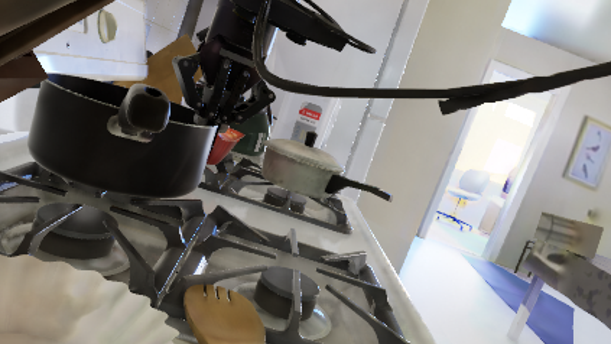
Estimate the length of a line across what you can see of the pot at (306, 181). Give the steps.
Physical size ≈ 5.5 cm
Edges: (320, 197), (329, 169)
Size in the image = sqrt((329 - 320)^2 + (197 - 169)^2) = 29 px
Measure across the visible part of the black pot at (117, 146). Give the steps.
Physical size ≈ 17.1 cm
Edges: (33, 114), (207, 158)
Size in the image = sqrt((207 - 33)^2 + (158 - 114)^2) = 179 px
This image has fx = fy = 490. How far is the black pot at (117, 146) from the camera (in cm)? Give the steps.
Depth = focal length * physical size / size in the image = 490 * 17.1 / 179 = 46.8 cm
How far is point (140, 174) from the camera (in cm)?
46.1
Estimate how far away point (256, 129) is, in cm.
115.0
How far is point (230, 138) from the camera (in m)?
0.89
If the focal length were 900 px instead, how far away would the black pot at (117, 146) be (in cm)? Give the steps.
Depth = focal length * physical size / size in the image = 900 * 17.1 / 179 = 86.0 cm
